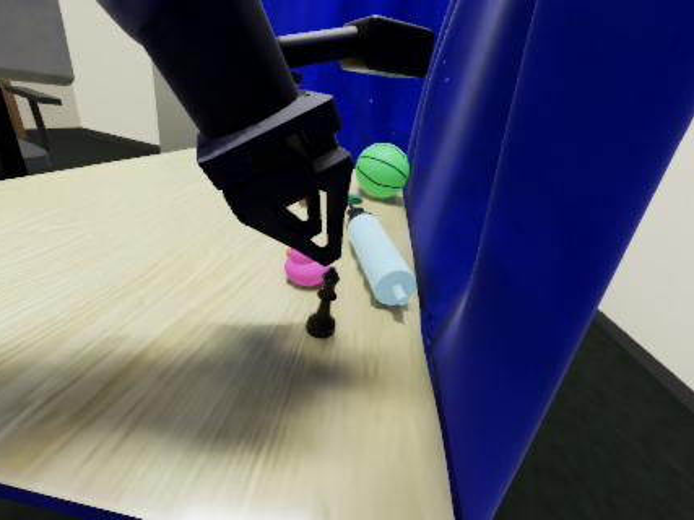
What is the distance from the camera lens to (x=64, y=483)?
13.8 cm

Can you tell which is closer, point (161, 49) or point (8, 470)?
point (161, 49)

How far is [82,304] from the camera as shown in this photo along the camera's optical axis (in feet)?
0.77

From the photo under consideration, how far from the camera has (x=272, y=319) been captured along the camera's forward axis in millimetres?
262

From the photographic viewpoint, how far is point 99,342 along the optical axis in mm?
208

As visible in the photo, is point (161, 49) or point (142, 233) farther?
point (142, 233)

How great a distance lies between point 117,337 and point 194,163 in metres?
0.56

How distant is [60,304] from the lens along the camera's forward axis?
230 mm

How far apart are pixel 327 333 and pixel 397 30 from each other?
0.717ft

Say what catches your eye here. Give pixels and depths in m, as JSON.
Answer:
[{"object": "light blue hand pump", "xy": [397, 275], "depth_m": 0.296}, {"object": "green ball", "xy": [386, 163], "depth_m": 0.648}]

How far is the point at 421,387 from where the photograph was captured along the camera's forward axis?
0.23 meters

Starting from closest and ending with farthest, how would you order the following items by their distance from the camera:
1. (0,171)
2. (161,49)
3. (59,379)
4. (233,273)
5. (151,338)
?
(161,49), (59,379), (151,338), (233,273), (0,171)

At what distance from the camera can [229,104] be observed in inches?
5.00

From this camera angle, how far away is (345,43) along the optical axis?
0.15 meters

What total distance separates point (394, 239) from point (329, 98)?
0.39 metres

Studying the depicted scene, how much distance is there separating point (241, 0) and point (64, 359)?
0.24 meters

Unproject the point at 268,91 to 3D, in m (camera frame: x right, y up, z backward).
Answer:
(-0.036, 0.078, -0.131)

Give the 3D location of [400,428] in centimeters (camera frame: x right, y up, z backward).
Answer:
(3.8, -11.7, -19.3)
